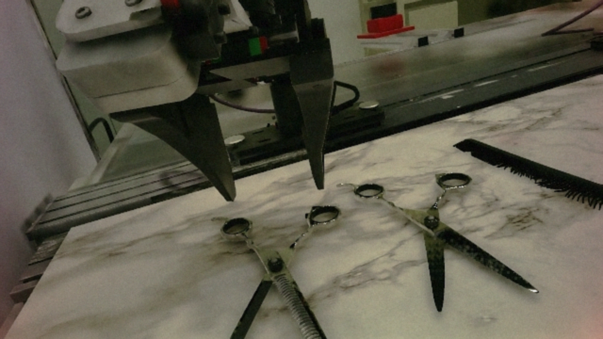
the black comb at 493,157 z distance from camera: 31.5 cm
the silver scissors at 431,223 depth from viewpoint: 23.4 cm
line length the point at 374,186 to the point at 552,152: 15.4 cm
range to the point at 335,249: 24.4 cm
